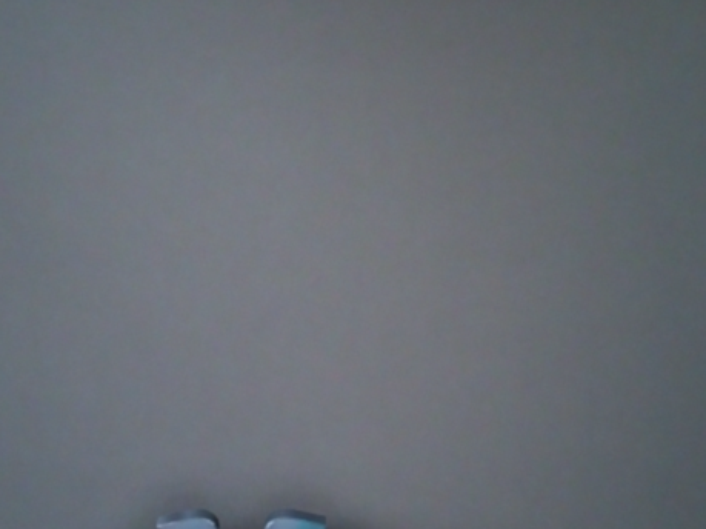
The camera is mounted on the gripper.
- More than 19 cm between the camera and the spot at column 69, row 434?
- nope
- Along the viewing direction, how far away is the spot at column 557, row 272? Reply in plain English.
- The depth is 13.5 cm.
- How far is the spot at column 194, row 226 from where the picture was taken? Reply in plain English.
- Looks like 13.3 cm.
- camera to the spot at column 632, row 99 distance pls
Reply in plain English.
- It's roughly 13.1 cm from the lens.
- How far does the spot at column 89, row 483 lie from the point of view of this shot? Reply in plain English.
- Close to 13.9 cm.
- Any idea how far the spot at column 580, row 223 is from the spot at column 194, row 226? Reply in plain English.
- Close to 3.3 cm.
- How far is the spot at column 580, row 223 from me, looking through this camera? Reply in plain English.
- Its depth is about 13.4 cm.
